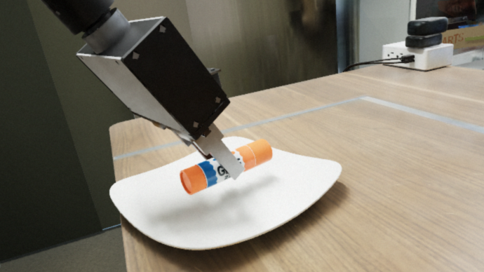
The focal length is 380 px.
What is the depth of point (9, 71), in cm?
167.5
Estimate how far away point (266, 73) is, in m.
2.04
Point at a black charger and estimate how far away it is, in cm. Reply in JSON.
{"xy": [440, 25], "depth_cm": 78.8}
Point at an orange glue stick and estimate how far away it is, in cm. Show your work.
Pixel: (200, 177)
Edge pixels: (199, 163), (209, 187)
Apparent size = sqrt((209 - 199)^2 + (187 - 163)^2) = 26 px
Real size ≈ 2.6 cm
Depth = focal length * real size / apparent size = 380 * 2.6 / 26 = 38.0 cm
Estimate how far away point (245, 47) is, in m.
1.96
